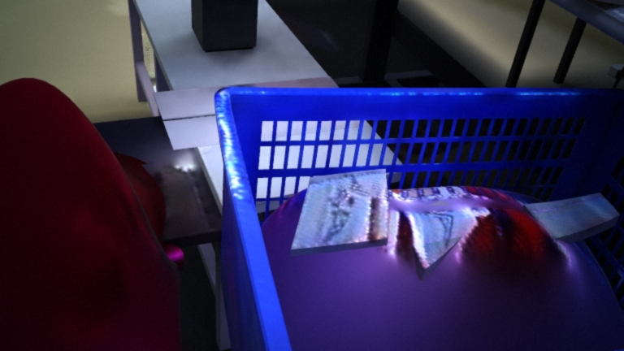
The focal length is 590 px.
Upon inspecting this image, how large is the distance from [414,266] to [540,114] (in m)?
0.310

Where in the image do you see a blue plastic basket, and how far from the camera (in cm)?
(242,246), 48.1 cm

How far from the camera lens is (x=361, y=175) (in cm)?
69.4

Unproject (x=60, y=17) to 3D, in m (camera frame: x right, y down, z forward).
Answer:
(-0.972, -0.611, 2.281)

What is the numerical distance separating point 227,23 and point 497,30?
5.788ft

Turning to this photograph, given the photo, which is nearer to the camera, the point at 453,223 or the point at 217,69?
the point at 453,223

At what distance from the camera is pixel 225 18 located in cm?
115.1

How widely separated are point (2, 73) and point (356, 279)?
1.703 metres

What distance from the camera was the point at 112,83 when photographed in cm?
192.4

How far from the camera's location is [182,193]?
0.867 metres

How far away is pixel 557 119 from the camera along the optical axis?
2.005 metres

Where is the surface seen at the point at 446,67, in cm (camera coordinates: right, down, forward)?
(37.1, -29.7, 162.8)

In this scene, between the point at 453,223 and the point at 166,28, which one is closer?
the point at 453,223

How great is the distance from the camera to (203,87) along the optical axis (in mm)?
1073

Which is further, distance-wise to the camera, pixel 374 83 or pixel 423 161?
pixel 374 83

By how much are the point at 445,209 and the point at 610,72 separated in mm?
1945

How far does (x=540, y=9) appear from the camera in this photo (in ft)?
6.463

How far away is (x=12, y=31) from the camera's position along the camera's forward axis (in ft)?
7.059
